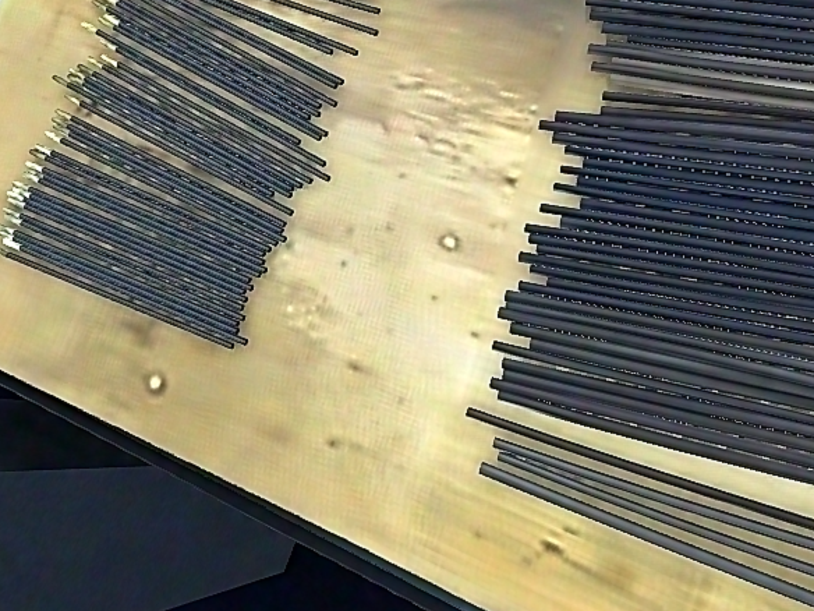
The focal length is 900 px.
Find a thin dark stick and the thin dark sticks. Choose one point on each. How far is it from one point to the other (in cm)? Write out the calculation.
Thin dark stick: pixel (517, 463), depth ≈ 31.4 cm
Thin dark sticks: pixel (654, 352), depth ≈ 30.8 cm
Offset in the image plane ≈ 6.1 cm
Depth offset = 31.4 - 30.8 = 0.6 cm
Total distance = sqrt(offset in the image plane^2 + depth offset^2) = sqrt(6.1^2 + 0.6^2) = 6.1 cm
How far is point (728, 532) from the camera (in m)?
0.288
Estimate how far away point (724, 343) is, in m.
0.301
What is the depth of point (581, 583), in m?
0.299
